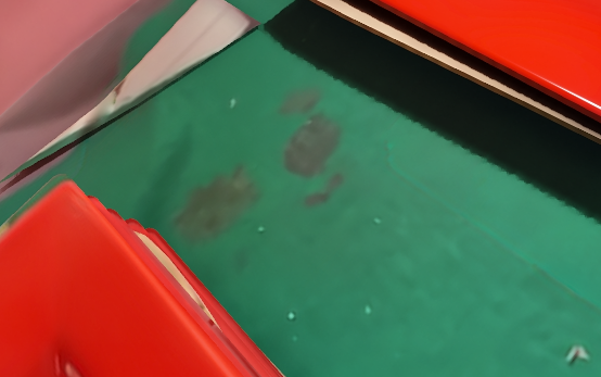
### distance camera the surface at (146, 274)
About 19.5 centimetres.

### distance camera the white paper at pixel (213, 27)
About 32.1 centimetres.

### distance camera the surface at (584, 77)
About 22.8 centimetres.

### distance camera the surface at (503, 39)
About 24.4 centimetres.

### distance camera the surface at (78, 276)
About 20.6 centimetres.

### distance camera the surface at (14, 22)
About 33.0 centimetres.

